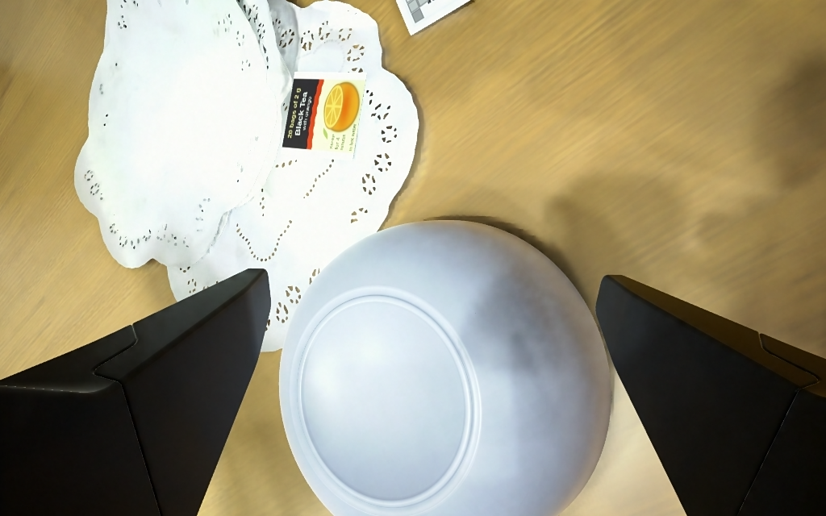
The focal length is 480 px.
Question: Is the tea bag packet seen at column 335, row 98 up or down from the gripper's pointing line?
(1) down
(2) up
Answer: 2

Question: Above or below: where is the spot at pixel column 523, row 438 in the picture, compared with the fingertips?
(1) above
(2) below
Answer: 2

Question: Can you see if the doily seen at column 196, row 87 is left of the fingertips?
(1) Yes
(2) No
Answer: 1

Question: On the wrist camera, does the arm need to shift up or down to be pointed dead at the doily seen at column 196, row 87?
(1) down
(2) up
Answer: 2

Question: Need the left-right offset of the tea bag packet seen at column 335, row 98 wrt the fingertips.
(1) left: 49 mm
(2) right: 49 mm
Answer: 1

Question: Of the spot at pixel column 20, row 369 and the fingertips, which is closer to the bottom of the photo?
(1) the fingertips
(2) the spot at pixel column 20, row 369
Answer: 2

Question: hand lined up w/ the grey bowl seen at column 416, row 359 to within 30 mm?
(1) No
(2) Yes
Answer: 1

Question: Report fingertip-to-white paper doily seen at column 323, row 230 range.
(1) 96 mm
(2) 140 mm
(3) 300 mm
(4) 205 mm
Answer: 4

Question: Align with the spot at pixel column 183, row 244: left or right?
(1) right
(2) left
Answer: 2

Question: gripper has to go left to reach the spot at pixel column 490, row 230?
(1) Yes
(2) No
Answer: 2

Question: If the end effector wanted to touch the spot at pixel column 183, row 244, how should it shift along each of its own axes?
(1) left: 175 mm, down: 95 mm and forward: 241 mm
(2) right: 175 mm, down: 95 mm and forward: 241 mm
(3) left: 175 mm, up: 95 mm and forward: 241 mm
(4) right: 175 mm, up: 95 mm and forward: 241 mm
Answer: 1

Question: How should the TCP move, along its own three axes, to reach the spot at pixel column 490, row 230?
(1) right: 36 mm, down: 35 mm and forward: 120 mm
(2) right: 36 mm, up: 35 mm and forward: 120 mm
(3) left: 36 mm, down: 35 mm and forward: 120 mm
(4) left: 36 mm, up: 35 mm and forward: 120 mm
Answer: 1

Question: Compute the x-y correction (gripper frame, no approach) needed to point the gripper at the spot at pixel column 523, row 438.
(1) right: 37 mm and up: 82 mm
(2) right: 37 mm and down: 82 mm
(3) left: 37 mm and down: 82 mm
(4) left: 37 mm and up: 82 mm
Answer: 2

